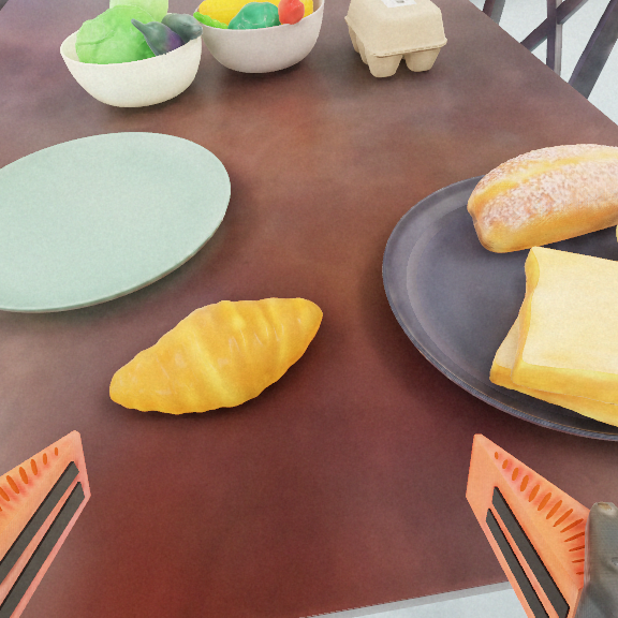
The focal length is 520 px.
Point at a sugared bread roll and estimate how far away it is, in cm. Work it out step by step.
Pixel: (517, 199)
Endpoints: (549, 147), (572, 237)
Size in the image = √((572 − 549)² + (237 − 147)²) = 93 px
Physical size ≈ 7.2 cm
Distance from the camera = focal length × physical size / size in the image = 520 × 7.2 / 93 = 40.3 cm
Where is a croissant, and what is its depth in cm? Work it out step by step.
Pixel: (173, 379)
Endpoints: (150, 410), (297, 298)
Size in the image = √((297 − 150)² + (410 − 298)²) = 185 px
Physical size ≈ 12.1 cm
Distance from the camera = focal length × physical size / size in the image = 520 × 12.1 / 185 = 34.0 cm
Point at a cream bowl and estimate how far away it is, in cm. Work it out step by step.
Pixel: (164, 75)
Endpoints: (68, 67), (196, 73)
Size in the image = √((196 − 68)² + (73 − 67)²) = 128 px
Physical size ≈ 14.6 cm
Distance from the camera = focal length × physical size / size in the image = 520 × 14.6 / 128 = 59.3 cm
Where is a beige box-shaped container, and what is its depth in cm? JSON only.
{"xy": [378, 30], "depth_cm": 60.2}
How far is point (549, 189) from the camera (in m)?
0.372
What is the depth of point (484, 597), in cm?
91.7
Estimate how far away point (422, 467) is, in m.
0.299
